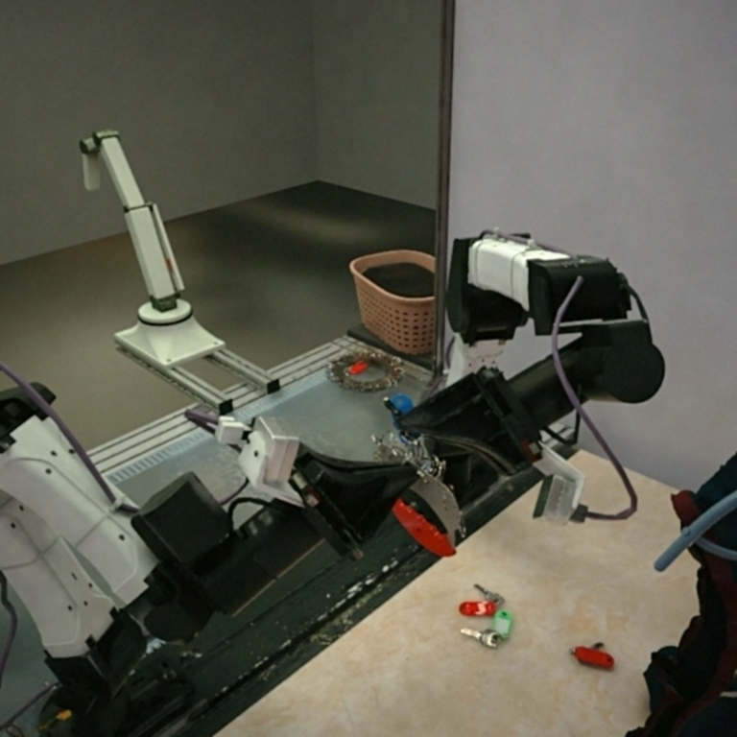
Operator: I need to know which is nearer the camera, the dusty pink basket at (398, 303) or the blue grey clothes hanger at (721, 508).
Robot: Closer: the blue grey clothes hanger
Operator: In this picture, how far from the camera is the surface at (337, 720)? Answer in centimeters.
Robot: Roughly 91.6 centimetres.
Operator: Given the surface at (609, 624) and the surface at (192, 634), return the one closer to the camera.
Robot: the surface at (192, 634)
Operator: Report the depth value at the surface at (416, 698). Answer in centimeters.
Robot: Approximately 94.2 centimetres.
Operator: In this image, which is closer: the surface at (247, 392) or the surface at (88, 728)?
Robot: The surface at (88, 728) is closer to the camera.
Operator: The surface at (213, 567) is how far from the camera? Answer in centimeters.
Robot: The depth is 68.3 centimetres.
